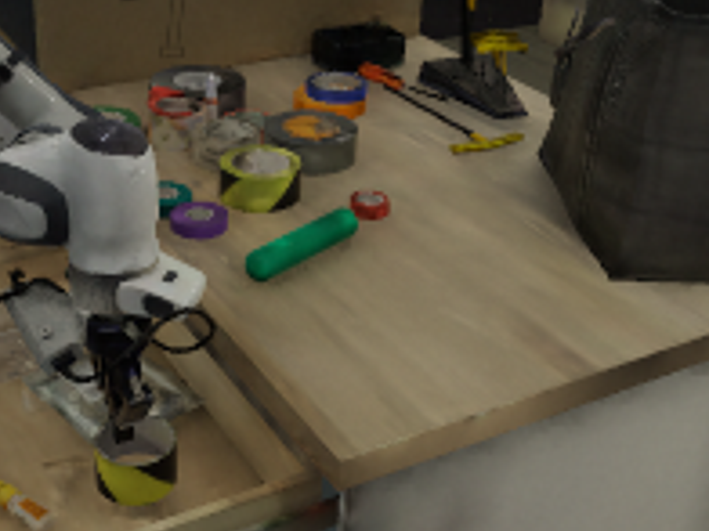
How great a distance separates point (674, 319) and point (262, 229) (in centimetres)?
50.1

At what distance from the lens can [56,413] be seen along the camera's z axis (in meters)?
1.263

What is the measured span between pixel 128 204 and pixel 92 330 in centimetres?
15.2

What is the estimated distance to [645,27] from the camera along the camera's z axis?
4.211 feet

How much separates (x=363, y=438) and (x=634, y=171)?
0.490 m

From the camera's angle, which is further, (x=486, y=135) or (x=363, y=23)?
(x=363, y=23)

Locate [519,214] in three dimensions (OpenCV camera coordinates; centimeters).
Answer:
(21.5, -6.8, 145.1)

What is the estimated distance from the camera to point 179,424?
1261mm

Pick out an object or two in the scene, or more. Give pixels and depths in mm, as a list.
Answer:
- dark grey bag (685, 135): 1253 mm
- tape roll (110, 478): 1093 mm

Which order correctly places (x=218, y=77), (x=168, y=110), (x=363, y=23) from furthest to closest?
(x=363, y=23)
(x=218, y=77)
(x=168, y=110)

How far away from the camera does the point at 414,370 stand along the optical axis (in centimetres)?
112.4

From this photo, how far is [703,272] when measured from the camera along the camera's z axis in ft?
4.302

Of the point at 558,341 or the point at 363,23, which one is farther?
the point at 363,23

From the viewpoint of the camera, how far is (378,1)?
6.625 feet

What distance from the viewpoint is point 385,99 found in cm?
180.5

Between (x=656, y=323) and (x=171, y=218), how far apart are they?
585 mm

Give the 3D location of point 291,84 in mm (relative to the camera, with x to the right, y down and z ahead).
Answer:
(-109, -310, 1845)

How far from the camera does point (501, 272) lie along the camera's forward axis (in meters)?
1.312
